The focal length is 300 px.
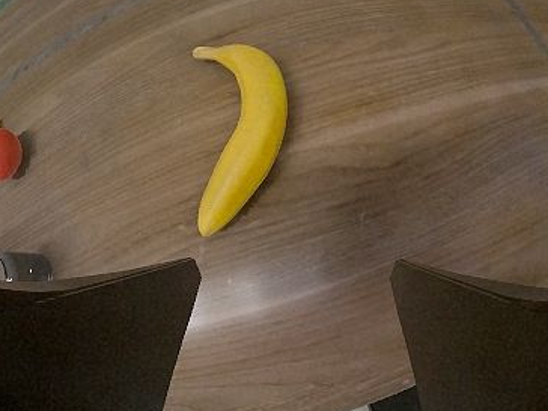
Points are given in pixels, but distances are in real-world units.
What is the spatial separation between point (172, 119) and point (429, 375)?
0.829 ft

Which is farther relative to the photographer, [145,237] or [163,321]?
[145,237]

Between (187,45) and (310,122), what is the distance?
0.484 feet

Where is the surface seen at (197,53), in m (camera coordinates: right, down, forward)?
(-0.069, -0.131, 0.232)

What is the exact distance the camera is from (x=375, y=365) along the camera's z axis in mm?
201

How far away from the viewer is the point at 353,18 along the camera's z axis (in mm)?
245

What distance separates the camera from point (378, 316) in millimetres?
206

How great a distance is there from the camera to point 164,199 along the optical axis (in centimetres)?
23.4

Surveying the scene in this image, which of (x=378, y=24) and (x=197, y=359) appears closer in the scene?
(x=197, y=359)

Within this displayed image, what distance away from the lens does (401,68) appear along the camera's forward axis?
23.3 cm

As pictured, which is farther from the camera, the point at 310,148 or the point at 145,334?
the point at 310,148

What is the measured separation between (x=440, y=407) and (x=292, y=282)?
16.3 centimetres

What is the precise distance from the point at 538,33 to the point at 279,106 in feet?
1.200

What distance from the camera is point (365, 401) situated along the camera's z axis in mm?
197

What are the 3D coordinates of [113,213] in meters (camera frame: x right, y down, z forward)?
(-0.141, 0.007, 0.237)

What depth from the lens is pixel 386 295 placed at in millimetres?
208

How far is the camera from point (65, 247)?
0.778 ft

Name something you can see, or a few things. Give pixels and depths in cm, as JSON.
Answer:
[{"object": "yellow banana", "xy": [265, 80], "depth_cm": 20.4}]
